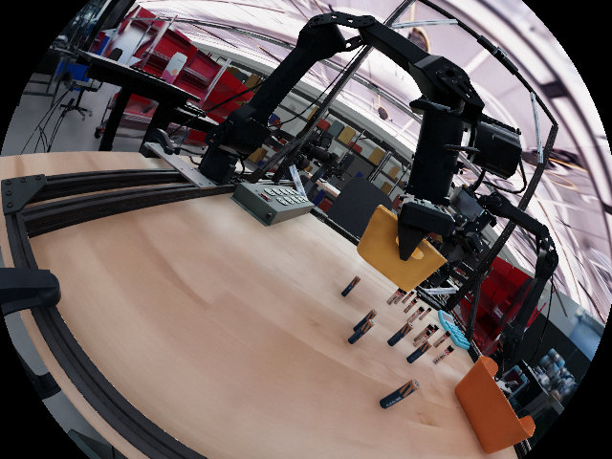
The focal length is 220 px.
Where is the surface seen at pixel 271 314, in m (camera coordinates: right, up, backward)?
(-0.039, -0.094, -0.226)

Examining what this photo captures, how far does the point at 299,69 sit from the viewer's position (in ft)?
1.030

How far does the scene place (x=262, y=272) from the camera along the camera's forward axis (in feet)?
0.942

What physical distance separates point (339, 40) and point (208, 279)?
1.454 feet

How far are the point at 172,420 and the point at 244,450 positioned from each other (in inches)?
1.97

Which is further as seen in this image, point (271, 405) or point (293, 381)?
point (293, 381)

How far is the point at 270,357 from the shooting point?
0.569 feet

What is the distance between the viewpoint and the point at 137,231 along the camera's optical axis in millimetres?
190

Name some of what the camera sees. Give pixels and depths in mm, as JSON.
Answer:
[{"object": "blue calculator", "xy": [455, 333], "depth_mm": 499}, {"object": "grey power strip", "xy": [274, 206], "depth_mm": 444}, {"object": "orange bin", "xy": [479, 382], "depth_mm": 218}, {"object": "yellow bin", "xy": [407, 277], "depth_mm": 293}]

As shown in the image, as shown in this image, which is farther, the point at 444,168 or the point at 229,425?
the point at 444,168

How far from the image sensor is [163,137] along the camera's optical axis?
0.350 metres

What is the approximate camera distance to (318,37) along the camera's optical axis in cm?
27.0

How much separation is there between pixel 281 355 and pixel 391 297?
34.9 centimetres

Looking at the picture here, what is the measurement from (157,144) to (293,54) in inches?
12.78

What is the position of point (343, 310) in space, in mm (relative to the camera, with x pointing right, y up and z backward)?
(60, -128, -325)

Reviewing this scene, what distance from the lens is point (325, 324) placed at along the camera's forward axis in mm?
266

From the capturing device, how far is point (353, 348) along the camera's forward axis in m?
0.251
